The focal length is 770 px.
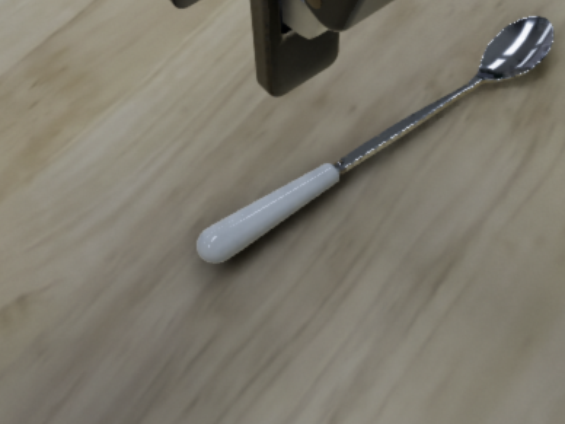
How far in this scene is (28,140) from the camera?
30.8cm

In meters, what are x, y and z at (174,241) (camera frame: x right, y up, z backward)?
(-0.040, -0.011, -0.282)

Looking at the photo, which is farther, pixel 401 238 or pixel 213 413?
pixel 401 238

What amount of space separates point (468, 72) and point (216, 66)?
0.350 ft

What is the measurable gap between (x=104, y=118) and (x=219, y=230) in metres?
0.082

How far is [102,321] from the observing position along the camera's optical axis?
26.5cm

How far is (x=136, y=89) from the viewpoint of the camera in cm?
32.3

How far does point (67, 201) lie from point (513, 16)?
0.208 meters

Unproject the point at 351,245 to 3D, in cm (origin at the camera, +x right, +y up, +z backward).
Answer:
(2.5, -1.2, -28.0)

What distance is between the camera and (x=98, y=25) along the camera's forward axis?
0.344 m

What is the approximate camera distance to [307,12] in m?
0.157

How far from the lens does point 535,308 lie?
0.267m

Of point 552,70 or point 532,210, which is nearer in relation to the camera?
point 532,210

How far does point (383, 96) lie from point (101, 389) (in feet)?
0.526

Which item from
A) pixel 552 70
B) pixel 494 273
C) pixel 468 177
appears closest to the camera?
pixel 494 273

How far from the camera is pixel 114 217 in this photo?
288mm

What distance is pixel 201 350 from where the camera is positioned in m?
0.259
